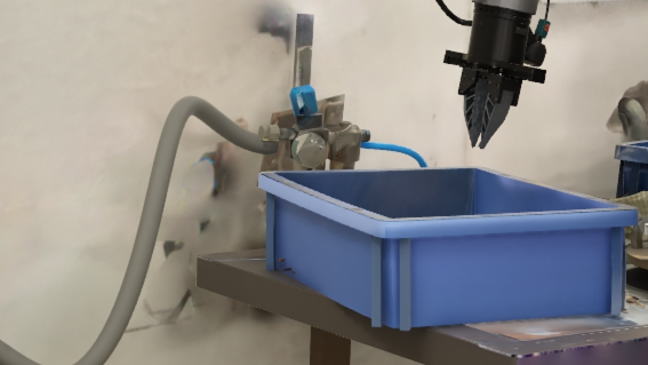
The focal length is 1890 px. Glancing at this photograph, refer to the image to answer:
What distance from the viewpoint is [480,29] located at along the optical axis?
2183mm

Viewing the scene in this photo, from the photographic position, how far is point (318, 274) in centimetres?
223.8

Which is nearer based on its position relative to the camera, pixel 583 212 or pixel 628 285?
pixel 583 212

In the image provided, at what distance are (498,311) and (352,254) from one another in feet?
0.580

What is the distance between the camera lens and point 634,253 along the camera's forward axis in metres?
2.366

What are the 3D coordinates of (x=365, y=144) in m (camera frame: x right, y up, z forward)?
(0.055, 0.051, 2.534)

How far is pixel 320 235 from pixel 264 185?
0.546ft

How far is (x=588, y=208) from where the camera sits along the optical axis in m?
2.199

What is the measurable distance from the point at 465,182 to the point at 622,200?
0.950 feet

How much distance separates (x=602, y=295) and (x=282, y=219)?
1.408 ft

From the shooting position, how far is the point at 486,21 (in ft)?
7.147

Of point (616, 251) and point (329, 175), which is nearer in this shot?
point (616, 251)

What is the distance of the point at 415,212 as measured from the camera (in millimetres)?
2458

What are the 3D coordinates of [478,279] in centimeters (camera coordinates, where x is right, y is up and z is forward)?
(16.9, -10.6, 206.9)

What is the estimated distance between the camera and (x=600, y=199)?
7.184 feet

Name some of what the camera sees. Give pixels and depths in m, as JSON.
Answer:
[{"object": "blue air hose", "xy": [405, 150], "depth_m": 2.592}, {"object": "blue crate", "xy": [482, 217], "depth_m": 2.042}]

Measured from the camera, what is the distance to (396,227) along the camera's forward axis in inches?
78.98
